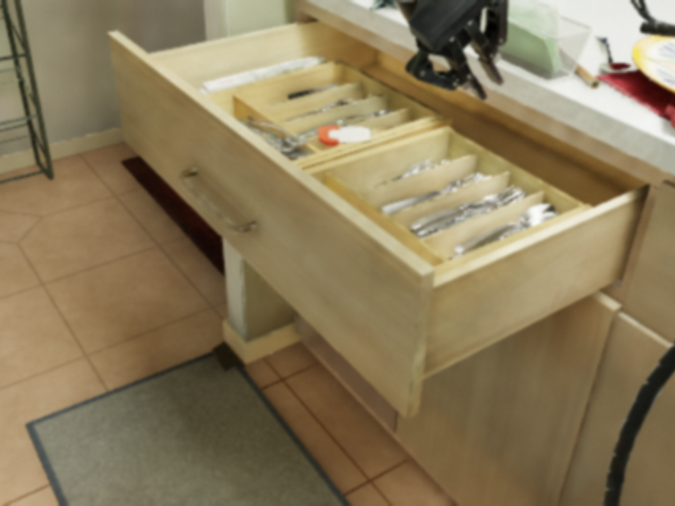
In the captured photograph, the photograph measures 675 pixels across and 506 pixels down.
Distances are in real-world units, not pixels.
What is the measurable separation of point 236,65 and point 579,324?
0.762 m

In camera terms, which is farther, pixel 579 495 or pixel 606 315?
pixel 579 495

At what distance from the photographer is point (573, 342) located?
1.095m

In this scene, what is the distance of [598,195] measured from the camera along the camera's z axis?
1171mm

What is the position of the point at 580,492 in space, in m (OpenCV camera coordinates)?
(0.375, 0.369, 1.184)

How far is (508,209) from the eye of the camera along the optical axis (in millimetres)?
1028

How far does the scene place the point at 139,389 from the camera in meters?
1.778

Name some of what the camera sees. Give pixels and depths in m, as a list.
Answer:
- fork (448,219): 1.023 m
- clear plastic bin (522,51): 0.995 m

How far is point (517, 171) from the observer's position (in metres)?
1.087

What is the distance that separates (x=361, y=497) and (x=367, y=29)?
0.915 m

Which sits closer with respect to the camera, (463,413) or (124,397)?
(463,413)

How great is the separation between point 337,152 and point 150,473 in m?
0.855

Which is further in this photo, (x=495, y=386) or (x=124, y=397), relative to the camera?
(x=124, y=397)

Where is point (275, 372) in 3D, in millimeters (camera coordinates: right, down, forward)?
(-149, 288, 1844)

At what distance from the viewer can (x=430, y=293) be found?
2.456 feet

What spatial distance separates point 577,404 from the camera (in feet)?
3.700

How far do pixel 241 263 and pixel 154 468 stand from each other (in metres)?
0.475

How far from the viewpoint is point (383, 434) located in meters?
1.693
